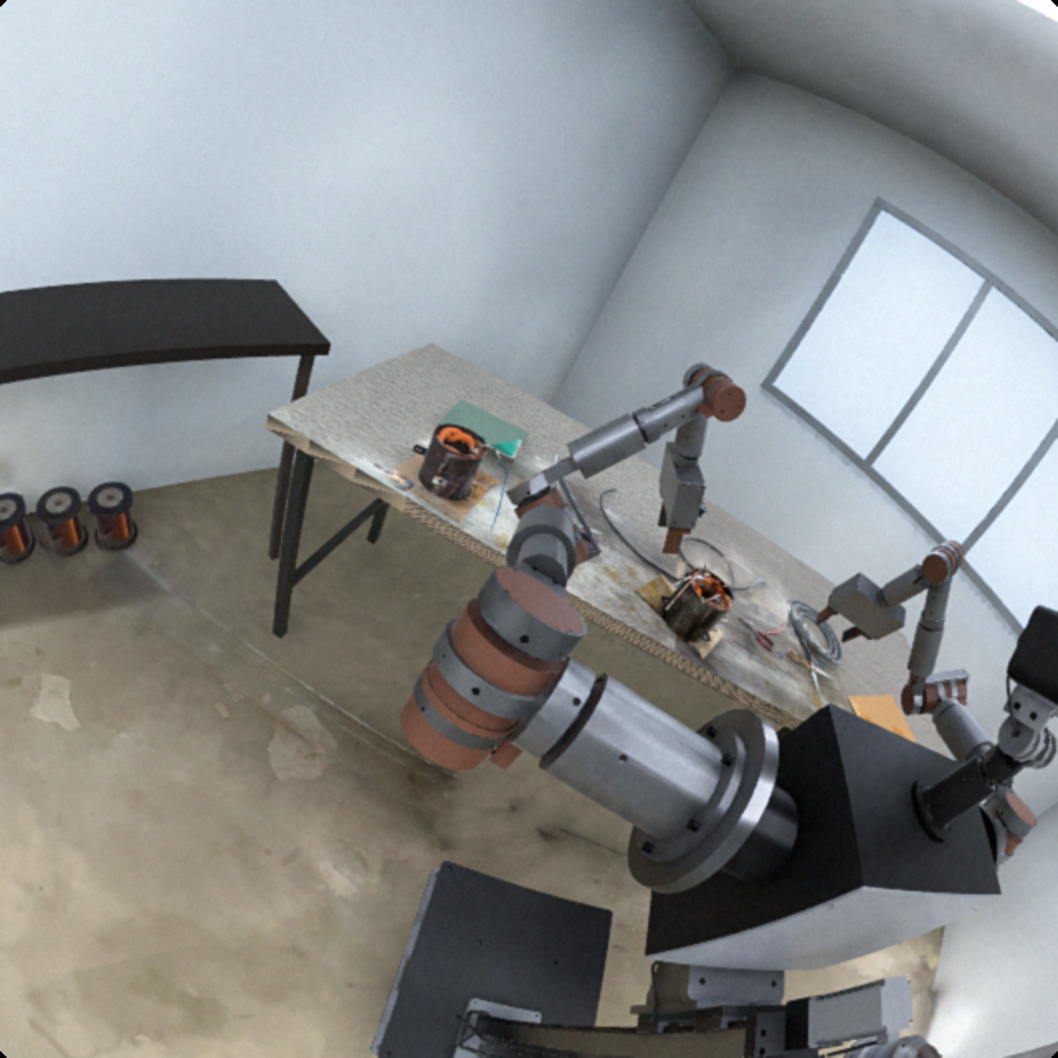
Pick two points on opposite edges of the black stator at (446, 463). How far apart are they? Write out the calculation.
Real size ≈ 17.2 cm
Endpoints: (423, 487), (477, 433)
Size in pixels = √((477 − 423)² + (487 − 433)²) = 76 px
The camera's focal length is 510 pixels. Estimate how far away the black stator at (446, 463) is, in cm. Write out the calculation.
Distance = focal length × real size / size in pixels = 510 × 17.2 / 76 = 115.4 cm
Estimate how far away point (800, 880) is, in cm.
29.7
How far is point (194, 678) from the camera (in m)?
1.39
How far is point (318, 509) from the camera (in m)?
2.23
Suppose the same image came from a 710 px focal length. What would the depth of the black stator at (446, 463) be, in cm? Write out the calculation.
Distance = focal length × real size / size in pixels = 710 × 17.2 / 76 = 160.7 cm
